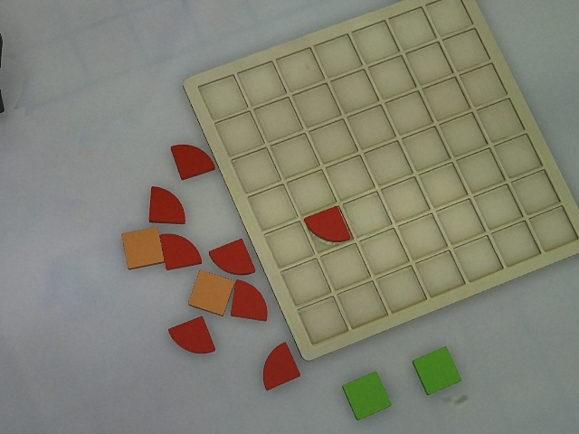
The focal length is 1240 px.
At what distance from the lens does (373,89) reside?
86.7 cm

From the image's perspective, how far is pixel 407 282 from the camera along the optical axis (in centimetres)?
83.4

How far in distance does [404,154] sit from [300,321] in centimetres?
13.8

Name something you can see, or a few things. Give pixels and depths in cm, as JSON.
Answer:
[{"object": "red quarter circle tile", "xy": [331, 221], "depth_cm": 83.7}, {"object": "beige grid board", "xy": [367, 89], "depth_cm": 86.8}, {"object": "green tile", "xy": [432, 379], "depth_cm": 81.6}]

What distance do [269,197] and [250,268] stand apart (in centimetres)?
5.2

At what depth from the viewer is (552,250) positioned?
842mm

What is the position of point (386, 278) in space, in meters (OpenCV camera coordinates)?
(0.066, 0.042, 0.834)

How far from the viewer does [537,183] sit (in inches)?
33.71

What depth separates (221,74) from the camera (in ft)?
2.83

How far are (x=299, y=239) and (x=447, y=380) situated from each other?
0.446 ft

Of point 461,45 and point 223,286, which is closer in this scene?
point 223,286

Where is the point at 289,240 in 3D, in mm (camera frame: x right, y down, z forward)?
(0, 16, 837)

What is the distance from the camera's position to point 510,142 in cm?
86.3

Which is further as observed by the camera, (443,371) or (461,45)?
(461,45)

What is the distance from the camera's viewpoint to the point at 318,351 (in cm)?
81.7

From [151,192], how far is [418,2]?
23.5 centimetres

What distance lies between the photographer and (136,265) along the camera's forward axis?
82.6 centimetres
